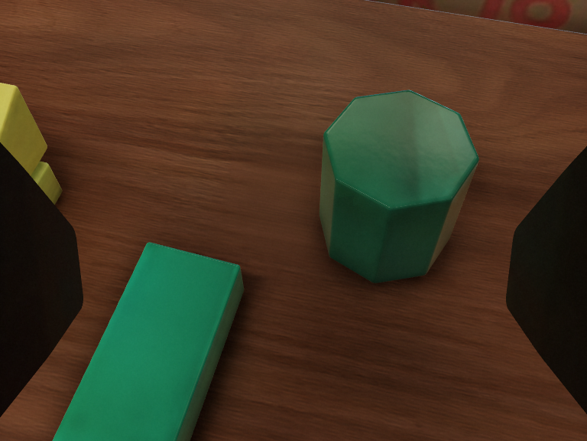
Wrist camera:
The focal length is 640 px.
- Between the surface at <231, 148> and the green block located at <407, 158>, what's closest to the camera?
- It's the green block located at <407, 158>.
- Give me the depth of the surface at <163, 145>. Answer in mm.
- Around 219 mm.
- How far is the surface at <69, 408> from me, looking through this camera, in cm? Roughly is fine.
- I'd say 16 cm.
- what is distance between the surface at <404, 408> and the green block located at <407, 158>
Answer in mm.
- My estimate is 66 mm.
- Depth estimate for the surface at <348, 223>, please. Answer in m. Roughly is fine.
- Close to 0.17 m.
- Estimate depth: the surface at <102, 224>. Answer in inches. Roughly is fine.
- About 8 in.
